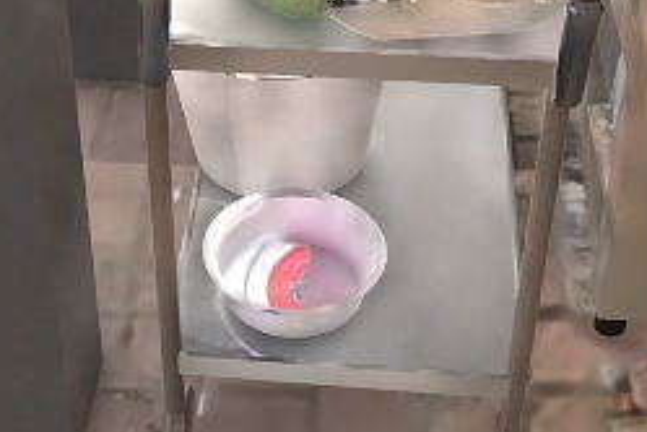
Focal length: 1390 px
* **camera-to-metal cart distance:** 1.33 m
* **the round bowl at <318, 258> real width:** 0.16 m
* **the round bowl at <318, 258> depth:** 1.36 m
